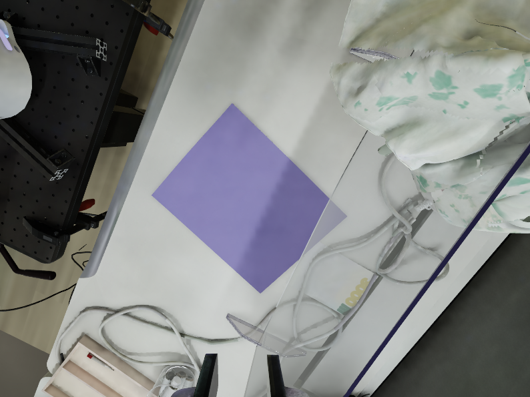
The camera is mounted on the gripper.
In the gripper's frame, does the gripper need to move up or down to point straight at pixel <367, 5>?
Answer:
Up.
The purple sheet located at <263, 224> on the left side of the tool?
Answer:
No.
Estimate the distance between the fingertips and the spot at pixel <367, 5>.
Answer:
About 284 millimeters.
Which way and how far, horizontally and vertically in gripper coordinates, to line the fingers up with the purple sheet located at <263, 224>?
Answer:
35 millimeters to the right / 33 millimeters up.
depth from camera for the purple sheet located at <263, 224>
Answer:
About 602 millimeters.
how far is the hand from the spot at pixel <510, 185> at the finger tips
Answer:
About 199 millimeters.
